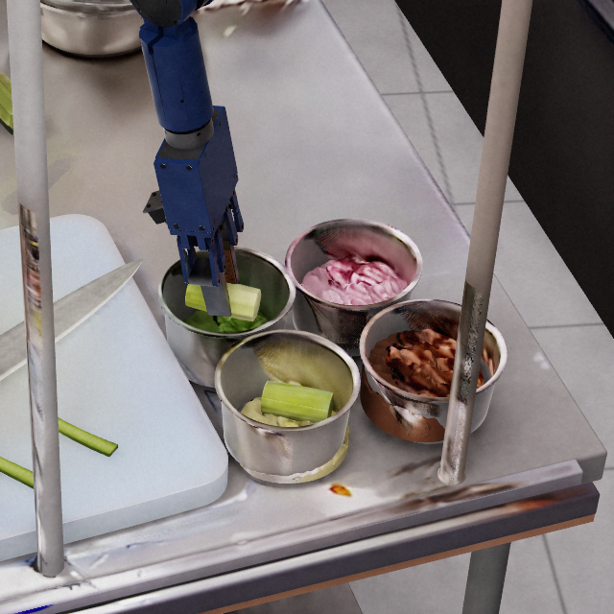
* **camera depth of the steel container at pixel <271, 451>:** 1.92 m
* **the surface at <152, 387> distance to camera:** 2.00 m
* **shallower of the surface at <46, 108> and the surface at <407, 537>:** The surface at <407, 537>
